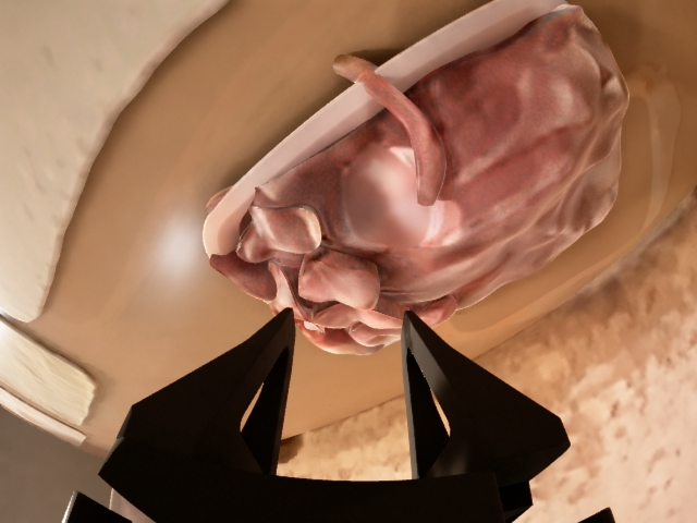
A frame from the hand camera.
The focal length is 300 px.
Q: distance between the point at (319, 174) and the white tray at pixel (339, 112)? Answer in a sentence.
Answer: The segment joining the point at (319, 174) and the white tray at pixel (339, 112) has a length of 1.1 in.
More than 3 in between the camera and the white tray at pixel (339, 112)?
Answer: yes
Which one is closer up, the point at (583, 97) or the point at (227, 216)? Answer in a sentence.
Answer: In the depth comparison of the point at (583, 97) and the point at (227, 216), the closer one is the point at (583, 97).
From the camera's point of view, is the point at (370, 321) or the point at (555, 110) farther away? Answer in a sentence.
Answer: Comparing how far the point at (555, 110) and the point at (370, 321) are from the camera, the farther is the point at (370, 321).
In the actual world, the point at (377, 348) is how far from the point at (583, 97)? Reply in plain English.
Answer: Straight-line distance, the point at (377, 348) to the point at (583, 97): 6.9 in.
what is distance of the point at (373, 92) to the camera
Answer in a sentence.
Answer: The camera sees the point at (373, 92) at a depth of 3.7 in.
